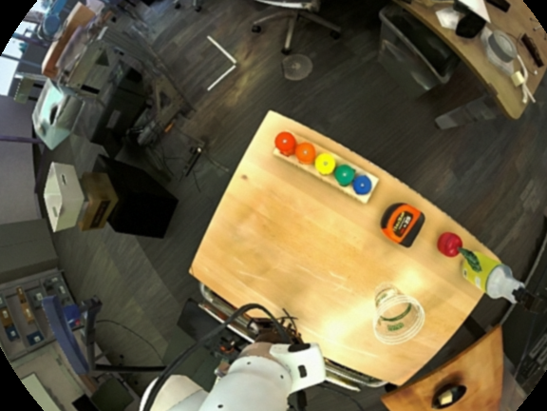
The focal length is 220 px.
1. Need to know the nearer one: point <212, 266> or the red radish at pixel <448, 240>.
The red radish at pixel <448, 240>
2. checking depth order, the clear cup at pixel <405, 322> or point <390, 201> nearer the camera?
The clear cup at pixel <405, 322>
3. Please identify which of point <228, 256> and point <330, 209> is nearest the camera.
Point <330, 209>
